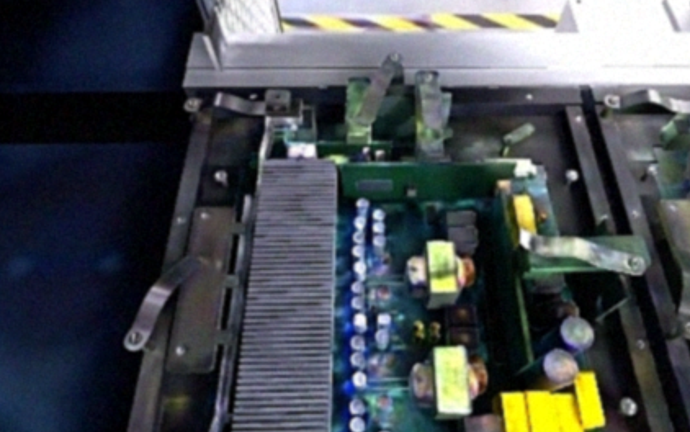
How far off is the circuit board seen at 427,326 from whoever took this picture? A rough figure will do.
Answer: Roughly 0.30 m.
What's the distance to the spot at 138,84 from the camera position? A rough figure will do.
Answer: Roughly 0.60 m from the viewpoint.
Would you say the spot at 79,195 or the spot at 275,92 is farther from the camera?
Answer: I think the spot at 79,195.
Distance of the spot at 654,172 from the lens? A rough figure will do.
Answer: Looks like 0.33 m.
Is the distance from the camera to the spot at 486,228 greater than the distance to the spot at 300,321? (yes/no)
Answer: yes
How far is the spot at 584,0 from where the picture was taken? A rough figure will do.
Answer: 0.96 m.
